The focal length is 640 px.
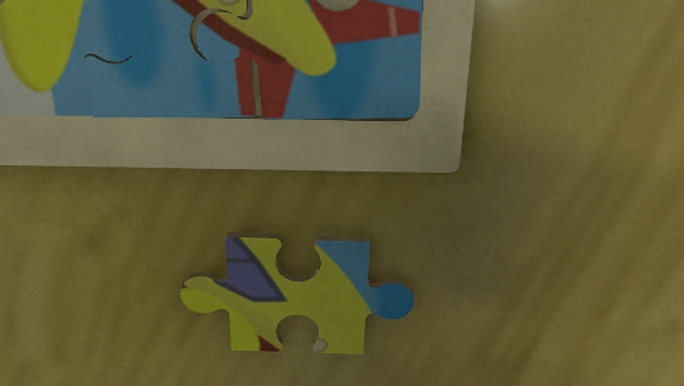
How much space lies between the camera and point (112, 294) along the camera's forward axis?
0.475 feet

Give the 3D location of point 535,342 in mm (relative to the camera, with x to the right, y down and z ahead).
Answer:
(46, 35, 149)

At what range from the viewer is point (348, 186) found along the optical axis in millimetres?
132

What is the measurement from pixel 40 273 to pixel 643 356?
14.0 cm

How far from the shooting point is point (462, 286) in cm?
14.2

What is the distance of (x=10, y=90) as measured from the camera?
0.120m

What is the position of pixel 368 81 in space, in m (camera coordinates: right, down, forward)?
(0.005, -0.021, 0.118)

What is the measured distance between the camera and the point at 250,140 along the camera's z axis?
4.87 inches

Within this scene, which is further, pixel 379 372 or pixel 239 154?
pixel 379 372

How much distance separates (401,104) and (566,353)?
7.6 centimetres

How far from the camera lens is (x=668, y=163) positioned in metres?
0.129

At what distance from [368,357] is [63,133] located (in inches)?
3.26

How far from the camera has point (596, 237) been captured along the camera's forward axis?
0.448 feet

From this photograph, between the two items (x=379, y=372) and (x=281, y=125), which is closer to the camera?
(x=281, y=125)

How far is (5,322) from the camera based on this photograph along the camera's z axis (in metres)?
0.149
